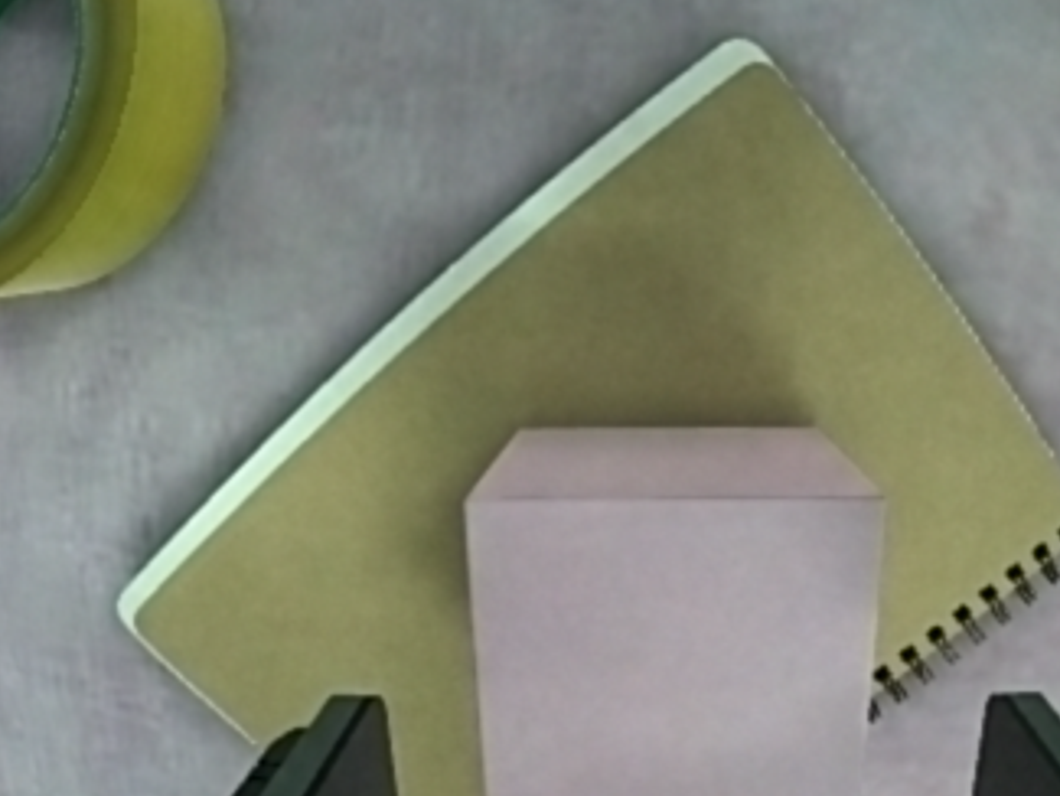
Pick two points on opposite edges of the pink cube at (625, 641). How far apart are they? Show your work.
Physical size ≈ 6.8 cm
Endpoints: (473, 641), (874, 641)
Size in pixels = 874 - 473 = 401 px
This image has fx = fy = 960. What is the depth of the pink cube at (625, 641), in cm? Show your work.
Depth = focal length * physical size / size in pixels = 960 * 6.8 / 401 = 16.3 cm
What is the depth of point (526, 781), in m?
0.167
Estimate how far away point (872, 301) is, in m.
0.211
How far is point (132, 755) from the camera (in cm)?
25.5
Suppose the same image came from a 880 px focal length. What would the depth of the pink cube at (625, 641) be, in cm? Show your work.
Depth = focal length * physical size / size in pixels = 880 * 6.8 / 401 = 14.9 cm
